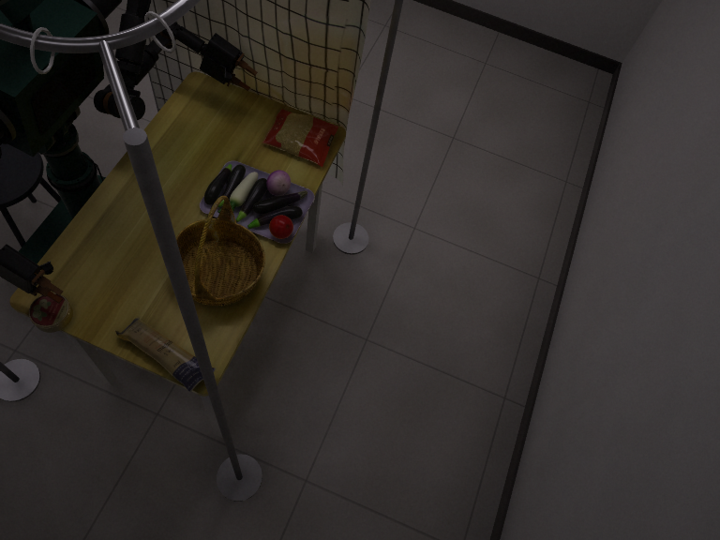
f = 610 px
The wicker basket at (239,259) is at a depth of 1.7m.
Of the dark eggplant at (216,191) and the long food package at (139,335), the one with the larger depth is the dark eggplant.
The picture puts the red pasta bag at (301,141) at a depth of 1.9m.
The segment joining the purple onion at (276,187) and the long food package at (139,335) has a length of 0.6m.
distance from the wicker basket at (239,259) to the dark eggplant at (216,191) is roughly 0.2m
Along the camera's viewing axis, the purple onion at (276,187) is 1.8m out.
The camera depth at the spot at (596,241) is 2.4m.
